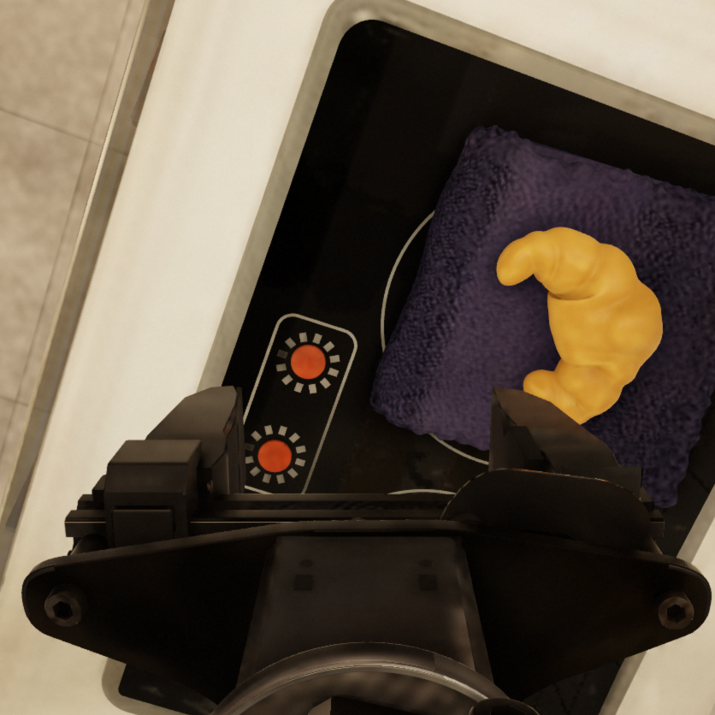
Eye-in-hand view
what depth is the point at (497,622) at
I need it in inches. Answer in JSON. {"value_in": 5.3}
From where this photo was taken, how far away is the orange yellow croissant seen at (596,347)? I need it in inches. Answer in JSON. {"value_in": 10.8}
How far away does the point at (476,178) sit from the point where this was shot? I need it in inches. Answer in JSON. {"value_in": 11.0}
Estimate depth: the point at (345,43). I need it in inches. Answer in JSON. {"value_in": 11.2}
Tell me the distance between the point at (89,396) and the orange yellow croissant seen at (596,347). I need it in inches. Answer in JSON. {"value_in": 6.8}
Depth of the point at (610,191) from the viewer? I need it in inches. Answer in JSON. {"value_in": 11.2}
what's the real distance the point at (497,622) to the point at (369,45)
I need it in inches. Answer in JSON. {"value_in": 8.0}
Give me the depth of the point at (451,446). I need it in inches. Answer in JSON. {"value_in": 12.6}
